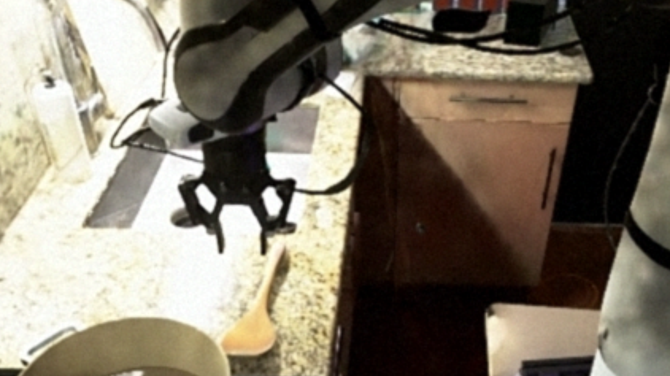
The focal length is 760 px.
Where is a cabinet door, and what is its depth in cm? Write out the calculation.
Position in the image: (485, 222)
Opposite edges: (397, 199), (553, 204)
Size in pixels = √((553 − 397)² + (204 − 199)²) = 156 px
Actual size ≈ 45.7 cm
Distance = focal length × actual size / size in pixels = 760 × 45.7 / 156 = 222.6 cm
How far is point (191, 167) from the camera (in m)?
1.821
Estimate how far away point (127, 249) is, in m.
1.336
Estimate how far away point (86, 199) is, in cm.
144.9
